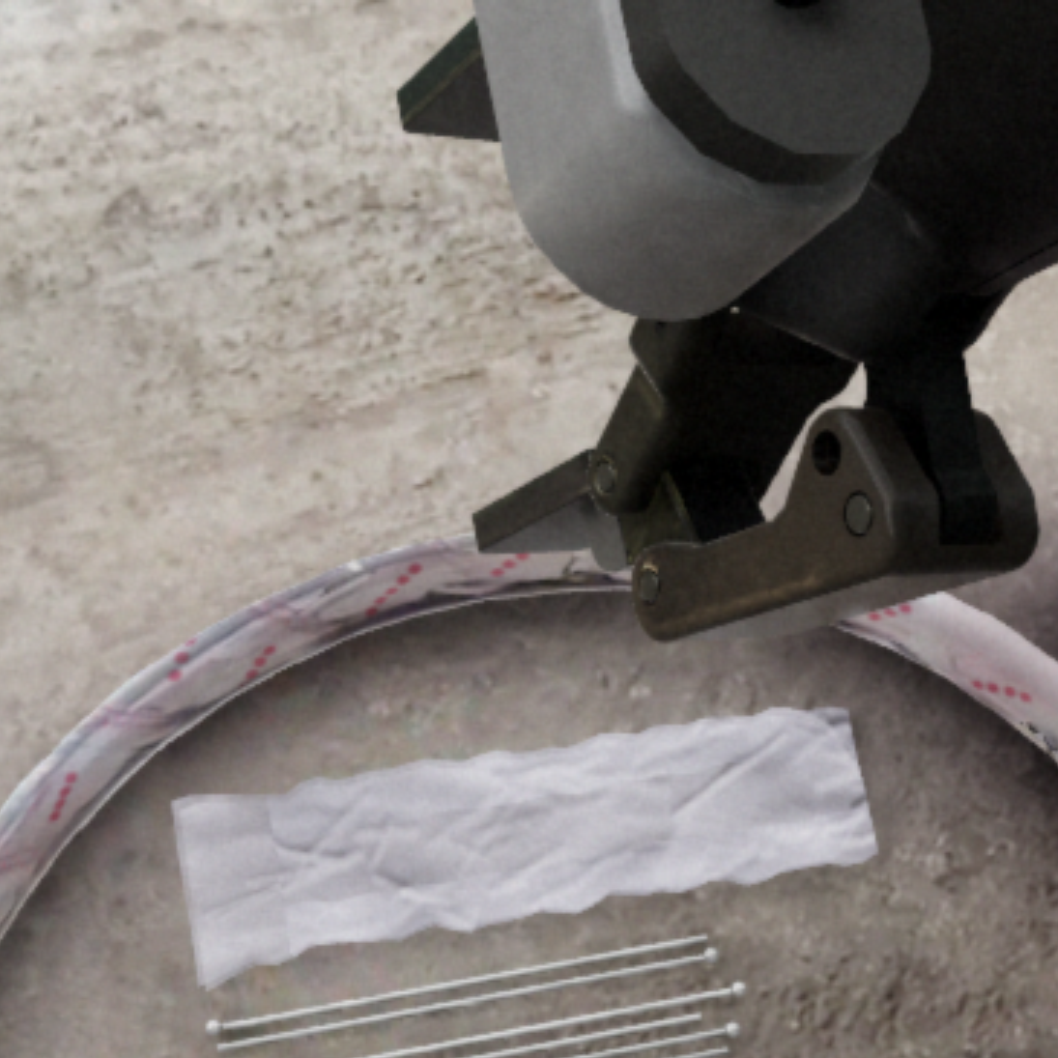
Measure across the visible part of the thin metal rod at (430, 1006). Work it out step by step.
Real span ≈ 16.1 cm
Endpoints: (218, 1046), (718, 953)
Span in pixels = √((718 − 218)² + (1046 − 953)²) = 509 px
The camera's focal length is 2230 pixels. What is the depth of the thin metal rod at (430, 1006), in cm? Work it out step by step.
Distance = focal length × real span ÷ span in pixels = 2230 × 16.1 ÷ 509 = 70.5 cm
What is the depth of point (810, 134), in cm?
18.5
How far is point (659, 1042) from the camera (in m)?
0.72
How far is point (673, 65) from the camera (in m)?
0.18
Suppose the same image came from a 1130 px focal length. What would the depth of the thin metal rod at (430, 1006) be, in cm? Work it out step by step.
Distance = focal length × real span ÷ span in pixels = 1130 × 16.1 ÷ 509 = 35.7 cm
